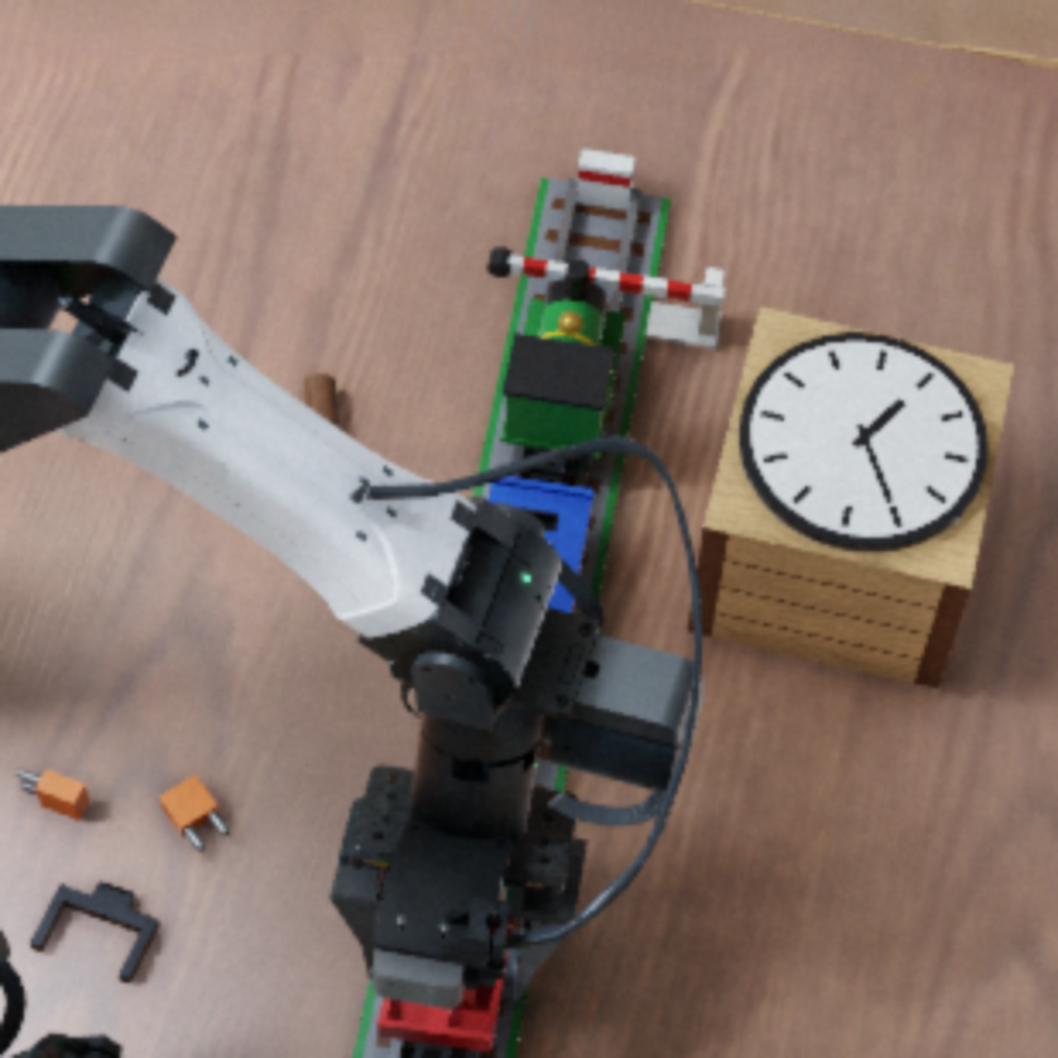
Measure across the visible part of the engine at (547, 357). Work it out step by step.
Real size ≈ 5.9 cm
Edge pixels: (510, 351), (615, 370)
Size in pixels = √((615 - 510)² + (370 - 351)²) = 107 px
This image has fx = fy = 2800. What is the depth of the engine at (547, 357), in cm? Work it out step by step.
Depth = focal length · real size / size in pixels = 2800 · 5.9 / 107 = 154.4 cm
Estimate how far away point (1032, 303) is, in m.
1.72
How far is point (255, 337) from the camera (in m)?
1.63
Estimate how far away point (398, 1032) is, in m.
1.37
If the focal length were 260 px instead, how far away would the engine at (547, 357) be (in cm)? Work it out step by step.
Depth = focal length · real size / size in pixels = 260 · 5.9 / 107 = 14.3 cm
